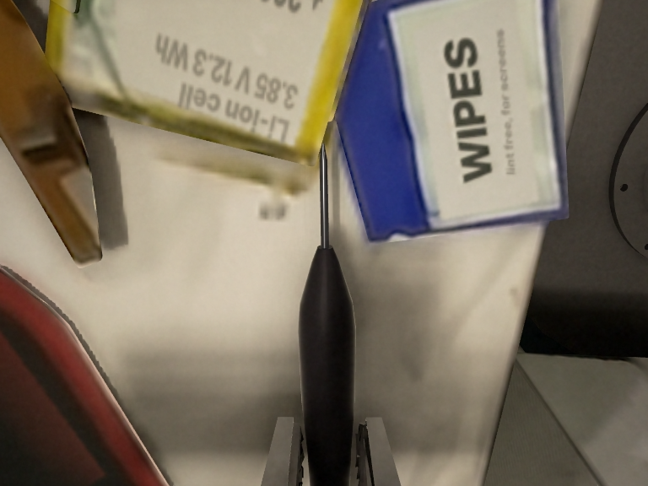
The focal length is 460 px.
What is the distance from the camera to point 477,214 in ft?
0.387

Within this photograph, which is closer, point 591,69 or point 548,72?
point 548,72

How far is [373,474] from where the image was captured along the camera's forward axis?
10.9cm

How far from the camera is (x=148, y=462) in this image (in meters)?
0.148

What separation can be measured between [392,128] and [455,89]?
0.055 feet

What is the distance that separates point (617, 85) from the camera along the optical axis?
1.624 feet

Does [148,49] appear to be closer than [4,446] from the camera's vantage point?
Yes

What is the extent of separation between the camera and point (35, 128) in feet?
0.334

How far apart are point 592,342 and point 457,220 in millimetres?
607

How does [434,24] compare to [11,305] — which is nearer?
[434,24]

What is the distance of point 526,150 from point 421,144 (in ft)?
0.084

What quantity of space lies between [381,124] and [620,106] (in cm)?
51.6

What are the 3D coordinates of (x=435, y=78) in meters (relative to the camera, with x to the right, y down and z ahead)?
(0.026, -0.038, 0.107)

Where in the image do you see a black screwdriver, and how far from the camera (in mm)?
(324, 348), 107 mm

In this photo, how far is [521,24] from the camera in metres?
0.102

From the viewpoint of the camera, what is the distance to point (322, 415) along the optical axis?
0.113 metres

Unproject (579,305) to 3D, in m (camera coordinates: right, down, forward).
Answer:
(0.330, 0.080, 0.592)

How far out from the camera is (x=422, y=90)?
0.108m
